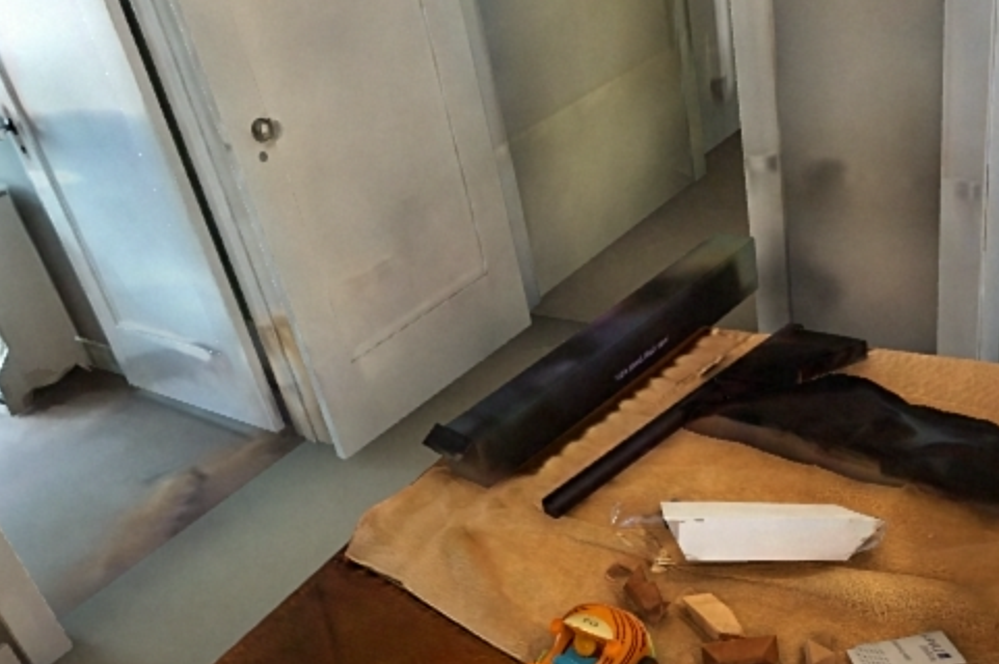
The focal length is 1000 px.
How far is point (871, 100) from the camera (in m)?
2.133
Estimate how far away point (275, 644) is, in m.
1.003
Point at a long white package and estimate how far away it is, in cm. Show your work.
Pixel: (744, 528)
Edges: (672, 531), (884, 531)
Span in the image = 884 − 672 = 212 px
Actual span ≈ 19.3 cm
Distance from the camera = focal length × actual span ÷ span in the image = 1000 × 19.3 ÷ 212 = 91.0 cm
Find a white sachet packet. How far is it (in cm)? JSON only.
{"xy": [896, 654], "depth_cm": 80.6}
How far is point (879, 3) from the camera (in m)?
2.017
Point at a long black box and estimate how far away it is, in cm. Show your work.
Pixel: (700, 291)
Edges: (580, 330), (621, 389)
Span in the image = √((621 − 580)² + (389 − 330)²) = 72 px
Actual span ≈ 9.2 cm
Distance from the camera = focal length × actual span ÷ span in the image = 1000 × 9.2 ÷ 72 = 127.8 cm
